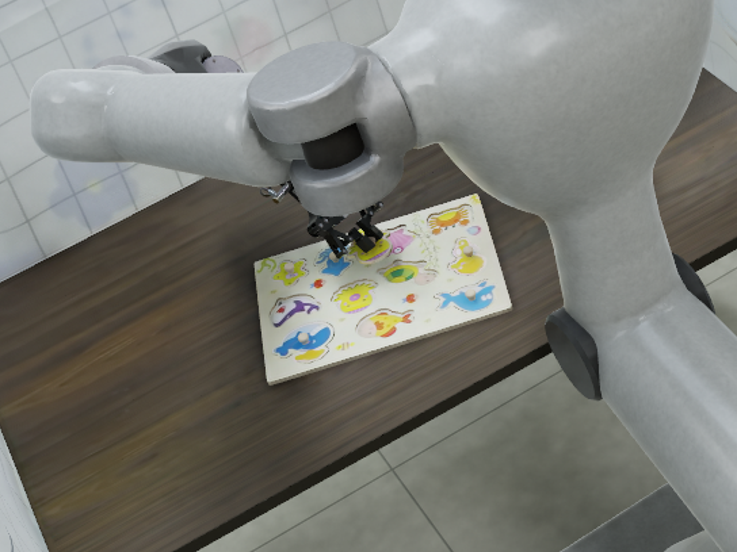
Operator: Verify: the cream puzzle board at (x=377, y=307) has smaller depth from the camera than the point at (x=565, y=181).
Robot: No.
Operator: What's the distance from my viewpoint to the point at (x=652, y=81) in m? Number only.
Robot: 1.34
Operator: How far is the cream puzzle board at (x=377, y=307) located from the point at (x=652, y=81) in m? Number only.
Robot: 0.60
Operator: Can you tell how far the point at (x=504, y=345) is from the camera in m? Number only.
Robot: 1.76
